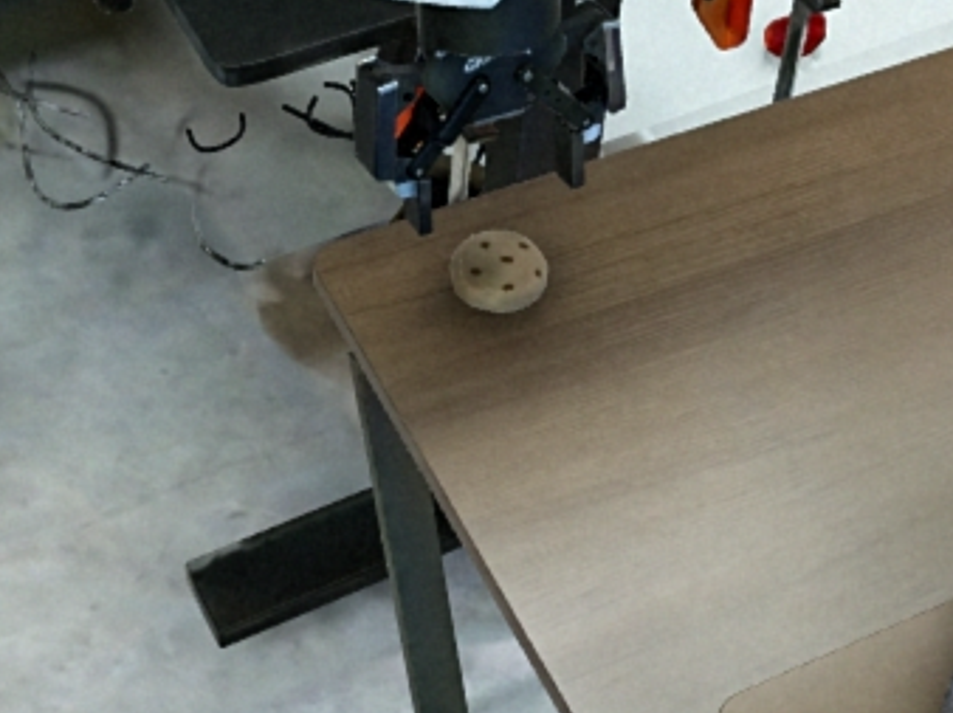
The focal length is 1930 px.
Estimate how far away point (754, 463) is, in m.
1.015
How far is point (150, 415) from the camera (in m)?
1.884
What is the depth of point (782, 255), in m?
1.122
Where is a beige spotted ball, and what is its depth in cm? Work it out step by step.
Pixel: (486, 271)
Opposite edges: (451, 271), (546, 271)
Size in pixels = 546 - 451 = 95 px
True size ~ 5.3 cm
Distance = focal length * true size / size in pixels = 1930 * 5.3 / 95 = 107.7 cm
